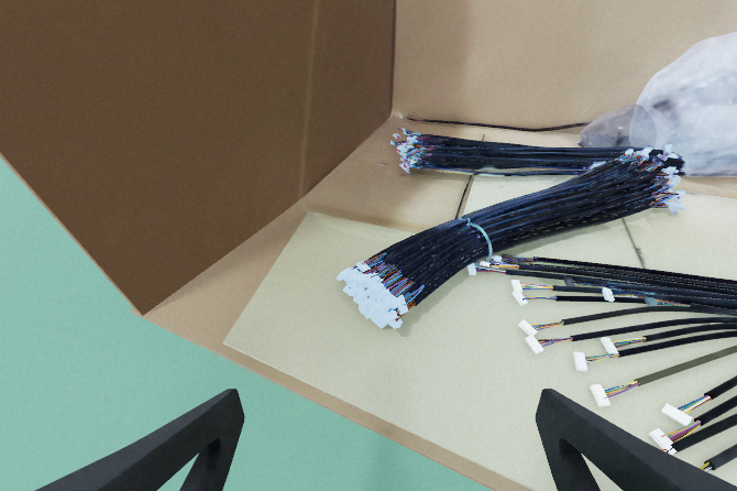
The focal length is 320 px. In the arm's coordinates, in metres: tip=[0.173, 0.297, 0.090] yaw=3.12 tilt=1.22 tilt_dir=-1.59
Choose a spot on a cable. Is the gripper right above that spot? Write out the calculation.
Cable: pixel (537, 258)
Spot straight below the gripper: (390, 486)
Offset right in the image ≈ 0.141 m
Offset up in the image ≈ 0.188 m
Image right, in the arm's axes = (cos(yaw), sin(yaw)) = (cos(3.12), sin(3.12)) = (-1.000, 0.022)
Image up, in the arm's axes = (-sin(yaw), cos(yaw)) = (-0.022, -1.000)
Move = offset right · image right + offset up · image up = 0.141 · (-1.000, 0.022) + 0.188 · (-0.022, -1.000) = (-0.145, -0.185) m
New position = tip + move = (0.173, 0.297) + (-0.145, -0.185) = (0.028, 0.112) m
Distance to move = √((-0.145)² + (-0.185)²) = 0.235 m
Lined up (within 0.02 m)? 0.235 ≥ 0.02, so no
